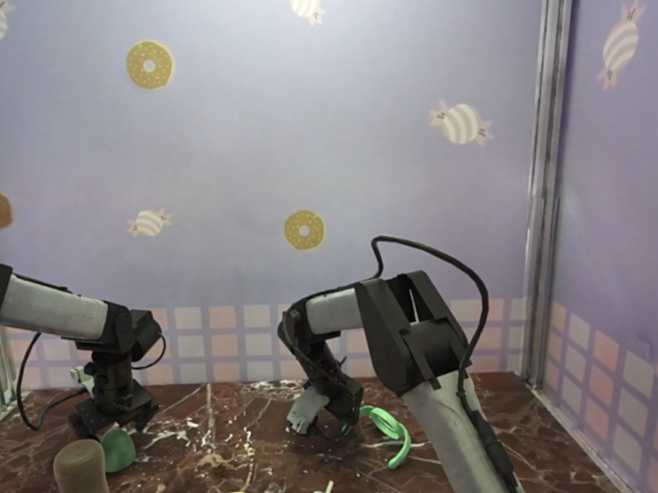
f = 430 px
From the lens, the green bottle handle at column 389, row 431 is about 32 inches away.
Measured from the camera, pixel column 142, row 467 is 29 inches away.
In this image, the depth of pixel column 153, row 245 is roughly 37 inches.
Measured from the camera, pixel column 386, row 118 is 36 inches away.
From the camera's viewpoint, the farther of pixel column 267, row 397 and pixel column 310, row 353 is pixel column 267, row 397.
